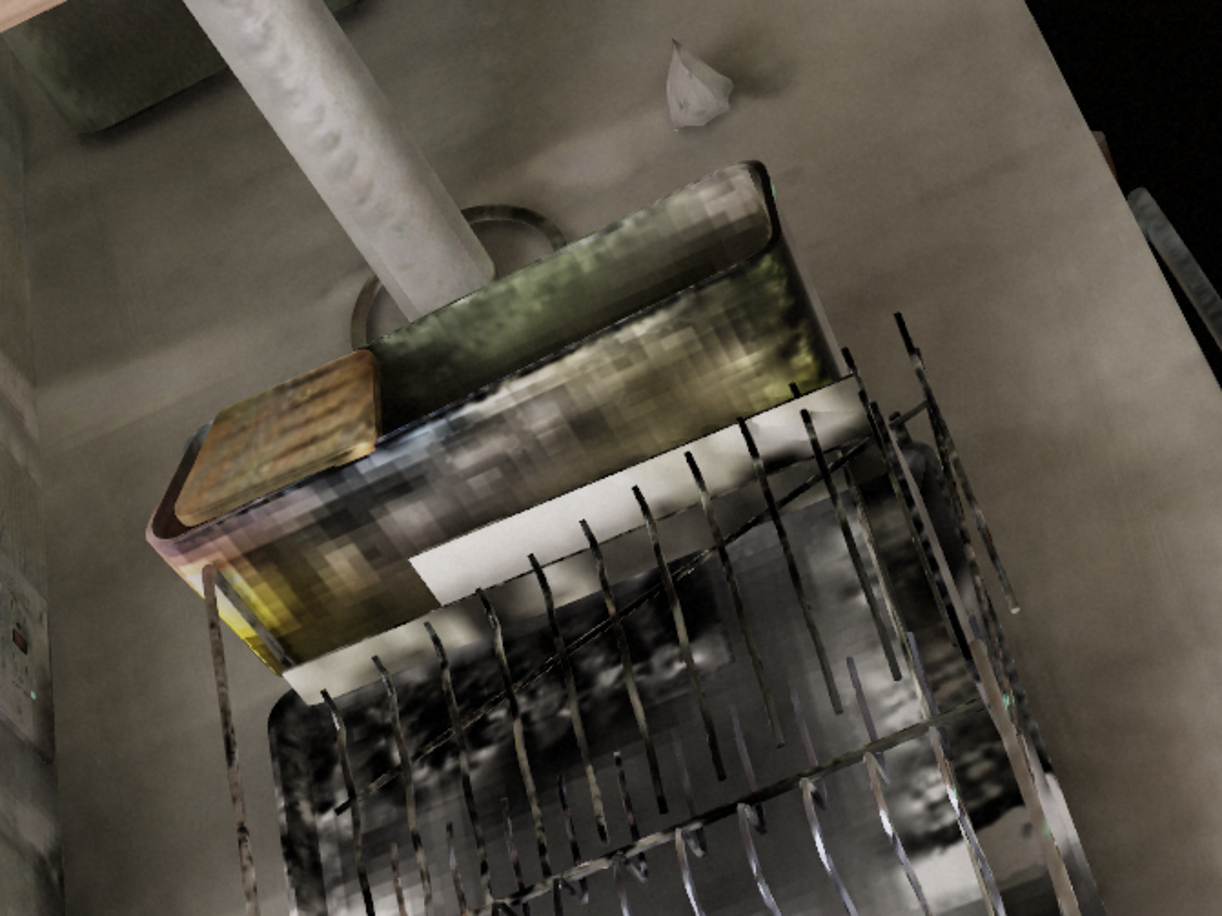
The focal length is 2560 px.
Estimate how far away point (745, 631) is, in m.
1.140
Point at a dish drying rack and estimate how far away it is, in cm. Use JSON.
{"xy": [798, 833], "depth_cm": 112.3}
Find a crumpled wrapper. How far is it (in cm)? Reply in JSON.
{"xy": [702, 91], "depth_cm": 146.0}
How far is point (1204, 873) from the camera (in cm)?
109.7
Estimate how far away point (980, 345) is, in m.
1.313
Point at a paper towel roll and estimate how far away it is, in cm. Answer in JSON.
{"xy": [405, 221], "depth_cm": 140.5}
